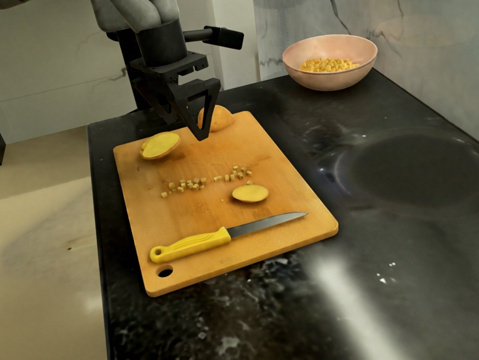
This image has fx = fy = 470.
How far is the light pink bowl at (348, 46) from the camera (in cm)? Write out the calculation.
Real span ≈ 16.6 cm
Opposite edges: (283, 62), (374, 62)
Span in pixels = 374 - 283 = 91 px
Depth = focal length × real span / span in pixels = 470 × 16.6 / 91 = 85.7 cm
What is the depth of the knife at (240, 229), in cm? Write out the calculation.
Real span ≈ 19.0 cm
Opposite edges: (150, 257), (301, 212)
Span in pixels = √((301 - 150)² + (257 - 212)²) = 158 px
Depth = focal length × real span / span in pixels = 470 × 19.0 / 158 = 56.5 cm
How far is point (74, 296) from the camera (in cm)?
164.8
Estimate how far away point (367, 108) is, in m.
0.786
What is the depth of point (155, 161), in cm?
71.4
